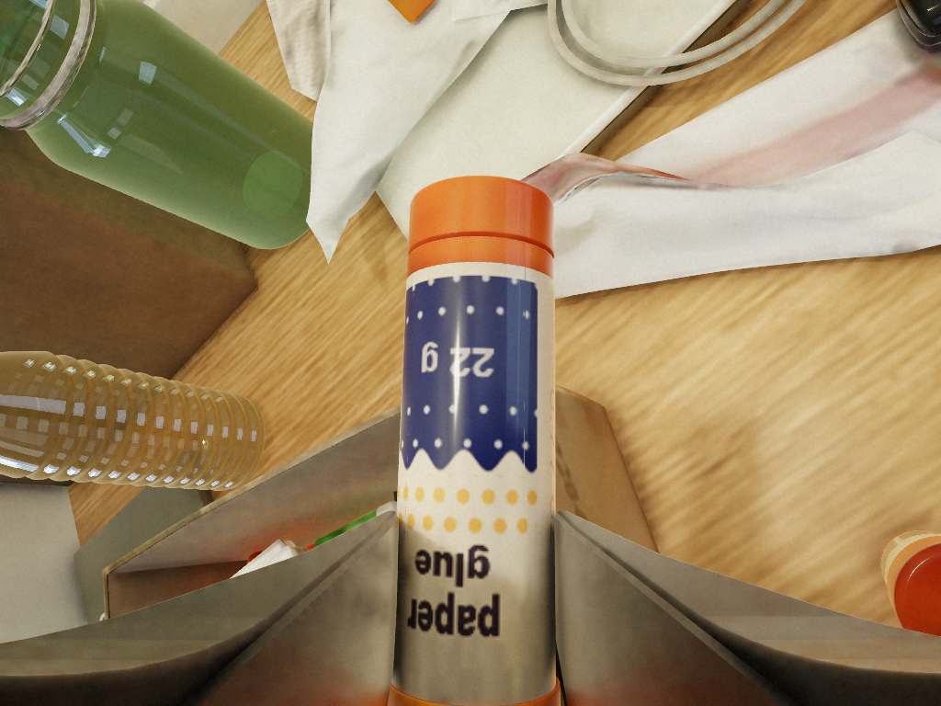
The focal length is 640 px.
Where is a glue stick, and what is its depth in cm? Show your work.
Location: (483, 453)
Edges: (399, 440), (555, 440)
Size in pixels = 555 - 399 = 156 px
Real size ~ 2.4 cm
Depth = focal length * real size / size in pixels = 640 * 2.4 / 156 = 9.8 cm
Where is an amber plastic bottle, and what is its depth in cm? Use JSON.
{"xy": [76, 407], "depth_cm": 28.6}
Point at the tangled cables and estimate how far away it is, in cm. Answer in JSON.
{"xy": [772, 28], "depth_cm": 26.8}
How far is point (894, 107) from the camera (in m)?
0.248
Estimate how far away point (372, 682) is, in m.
0.079
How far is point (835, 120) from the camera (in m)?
0.260
